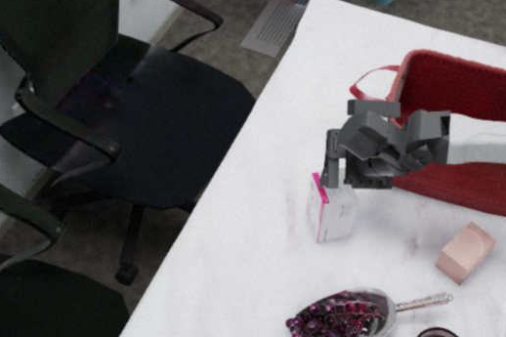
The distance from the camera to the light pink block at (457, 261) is 136 centimetres.
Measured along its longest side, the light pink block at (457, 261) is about 11 centimetres.
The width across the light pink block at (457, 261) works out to 7 centimetres.
